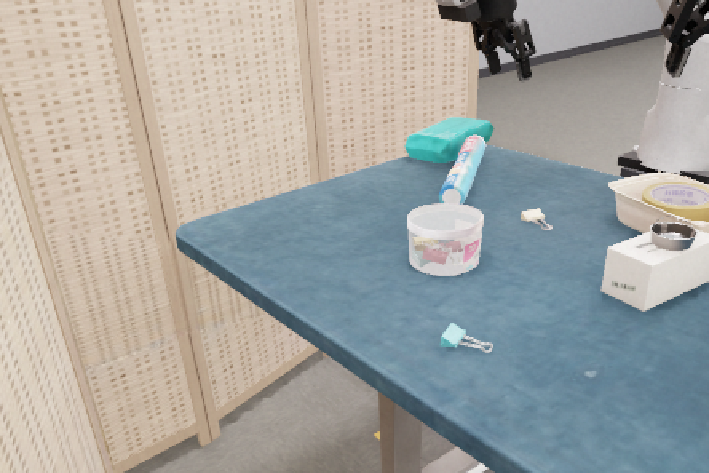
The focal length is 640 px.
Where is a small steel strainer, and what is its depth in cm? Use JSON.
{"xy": [661, 235], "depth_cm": 78.0}
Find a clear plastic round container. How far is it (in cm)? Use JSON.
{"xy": [431, 259], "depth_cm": 84.9}
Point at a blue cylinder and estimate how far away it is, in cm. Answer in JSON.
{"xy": [460, 184], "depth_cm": 104.9}
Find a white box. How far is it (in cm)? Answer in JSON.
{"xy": [657, 270], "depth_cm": 73.1}
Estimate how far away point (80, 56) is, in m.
1.177
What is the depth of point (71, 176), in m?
1.239
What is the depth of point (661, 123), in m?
1.122
